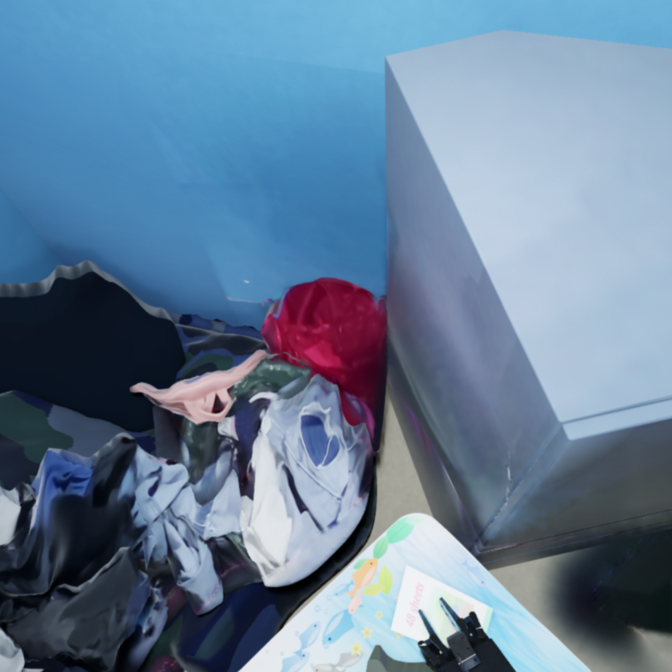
[request] Tell me if the dark grey clothing near (87, 609) is nearer to the camera than 1 ft.
[reply] nope
[request] What's the distance between the red cloth near (336, 311) and the light blue garment near (190, 540)?
[reply] 1.8 ft
[request] camera to the red cloth near (336, 311) distance pls
[reply] 4.8 ft
[request] How far does the camera sit from the spot at pixel (36, 153)?
[reply] 4.4 ft
[request] At what distance from the camera does the light blue garment near (190, 540) appear?
[reply] 4.4 ft
[request] The spot at pixel (168, 652) — depth?
[reply] 4.9 ft
